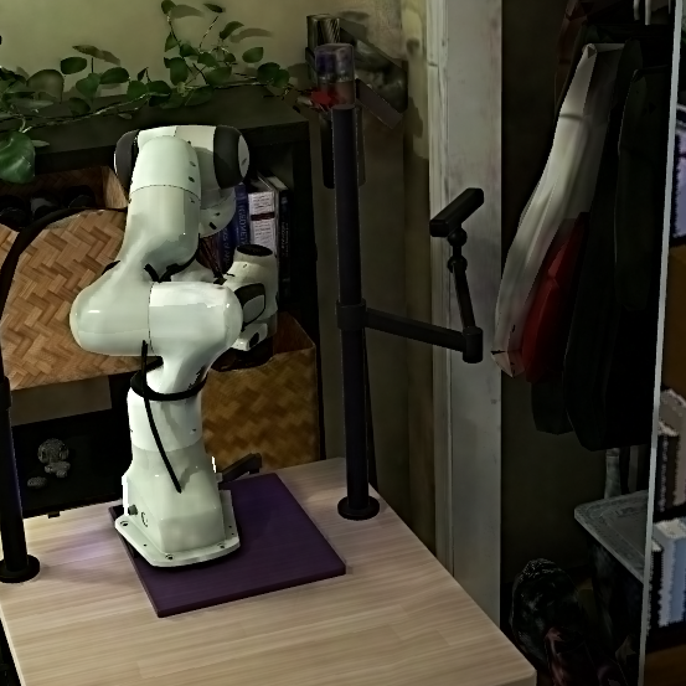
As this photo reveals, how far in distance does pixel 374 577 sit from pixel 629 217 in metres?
0.973

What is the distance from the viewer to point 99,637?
1.955 metres

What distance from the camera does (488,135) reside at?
3013mm

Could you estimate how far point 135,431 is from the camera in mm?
2121

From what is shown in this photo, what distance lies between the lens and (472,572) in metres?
3.435

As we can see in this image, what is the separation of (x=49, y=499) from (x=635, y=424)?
1.213 m

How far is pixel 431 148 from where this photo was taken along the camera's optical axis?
3.038 metres

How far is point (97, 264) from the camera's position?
8.125 feet

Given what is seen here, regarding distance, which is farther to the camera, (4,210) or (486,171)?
(486,171)

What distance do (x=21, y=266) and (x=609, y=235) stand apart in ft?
3.696

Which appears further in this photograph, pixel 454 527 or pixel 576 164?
pixel 454 527

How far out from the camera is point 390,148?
3.240 meters

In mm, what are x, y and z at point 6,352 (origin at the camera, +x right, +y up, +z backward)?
(-599, -18, -2498)

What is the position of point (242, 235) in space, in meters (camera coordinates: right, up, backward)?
(-0.198, 0.213, -2.771)

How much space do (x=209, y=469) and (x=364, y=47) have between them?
1285 millimetres

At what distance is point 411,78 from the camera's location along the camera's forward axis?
3.129 metres

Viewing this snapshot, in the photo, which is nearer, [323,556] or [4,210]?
[323,556]
